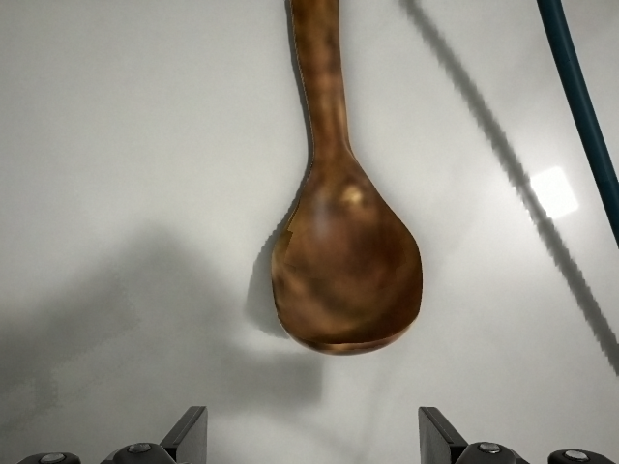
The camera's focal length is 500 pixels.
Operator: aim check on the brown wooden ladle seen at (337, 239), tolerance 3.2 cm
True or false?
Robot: false
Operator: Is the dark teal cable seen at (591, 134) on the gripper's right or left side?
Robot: right
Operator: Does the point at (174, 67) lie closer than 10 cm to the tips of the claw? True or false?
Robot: false
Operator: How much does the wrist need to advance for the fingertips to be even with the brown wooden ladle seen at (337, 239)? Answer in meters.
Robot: 0.109 m
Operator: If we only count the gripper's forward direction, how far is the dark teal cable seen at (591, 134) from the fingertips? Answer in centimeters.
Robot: 4.3 cm
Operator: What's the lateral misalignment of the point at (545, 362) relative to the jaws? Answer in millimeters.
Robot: right 131 mm
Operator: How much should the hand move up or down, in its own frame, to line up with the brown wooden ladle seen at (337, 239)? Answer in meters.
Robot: up 0.069 m
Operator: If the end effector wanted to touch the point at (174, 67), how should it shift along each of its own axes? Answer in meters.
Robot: left 0.082 m / up 0.172 m / forward 0.118 m
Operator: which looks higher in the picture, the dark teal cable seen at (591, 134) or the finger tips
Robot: the dark teal cable seen at (591, 134)
